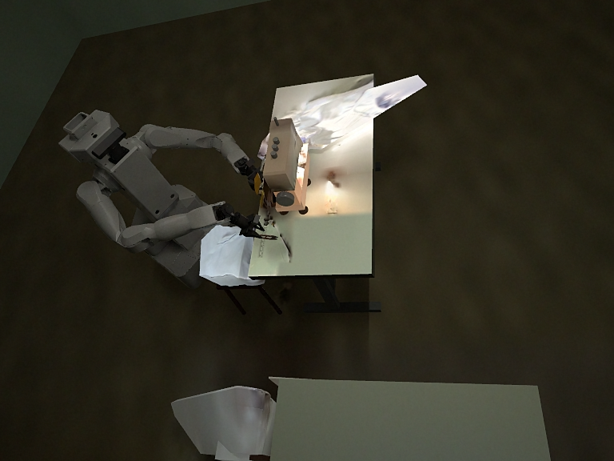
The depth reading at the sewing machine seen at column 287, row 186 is 1.96 m.
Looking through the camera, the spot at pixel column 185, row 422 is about 2.26 m away.
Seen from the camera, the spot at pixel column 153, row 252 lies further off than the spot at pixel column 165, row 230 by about 0.88 m.
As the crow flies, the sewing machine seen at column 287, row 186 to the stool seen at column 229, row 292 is 0.87 m.
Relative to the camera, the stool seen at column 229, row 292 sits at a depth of 2.54 m.
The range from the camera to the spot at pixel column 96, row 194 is 2.15 m.
